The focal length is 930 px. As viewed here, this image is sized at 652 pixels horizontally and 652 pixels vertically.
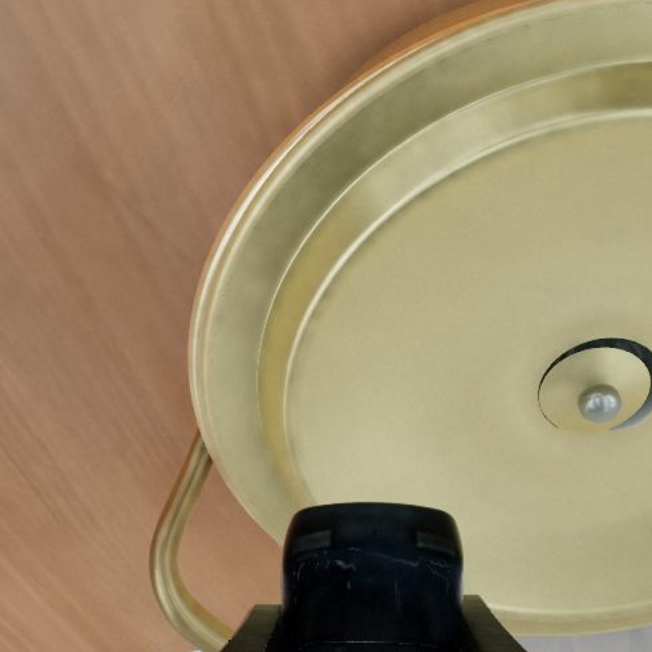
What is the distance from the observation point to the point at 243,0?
0.222 m

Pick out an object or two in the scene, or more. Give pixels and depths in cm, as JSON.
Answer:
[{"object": "gold pot", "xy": [187, 623], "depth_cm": 20.8}]

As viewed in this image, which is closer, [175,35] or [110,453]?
[175,35]

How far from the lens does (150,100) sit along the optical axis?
9.32 inches

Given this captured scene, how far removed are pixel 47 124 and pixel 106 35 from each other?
0.029 m

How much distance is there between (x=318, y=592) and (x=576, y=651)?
218 millimetres

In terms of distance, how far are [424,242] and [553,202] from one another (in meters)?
0.024

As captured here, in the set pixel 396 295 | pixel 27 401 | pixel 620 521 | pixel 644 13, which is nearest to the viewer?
pixel 644 13

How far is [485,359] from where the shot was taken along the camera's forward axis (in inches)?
7.67

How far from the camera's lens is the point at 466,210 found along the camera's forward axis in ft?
0.549

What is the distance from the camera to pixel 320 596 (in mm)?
133

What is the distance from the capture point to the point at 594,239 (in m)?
0.176

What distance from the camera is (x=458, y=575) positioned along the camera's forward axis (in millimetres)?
133

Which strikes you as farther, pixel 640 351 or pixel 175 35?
pixel 175 35

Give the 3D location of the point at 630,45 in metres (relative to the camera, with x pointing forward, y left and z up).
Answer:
(0.154, -0.050, 0.046)

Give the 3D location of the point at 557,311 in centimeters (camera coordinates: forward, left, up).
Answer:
(18.8, -4.7, 0.3)

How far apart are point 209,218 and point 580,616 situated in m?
0.142

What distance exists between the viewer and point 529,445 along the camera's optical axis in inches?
8.23
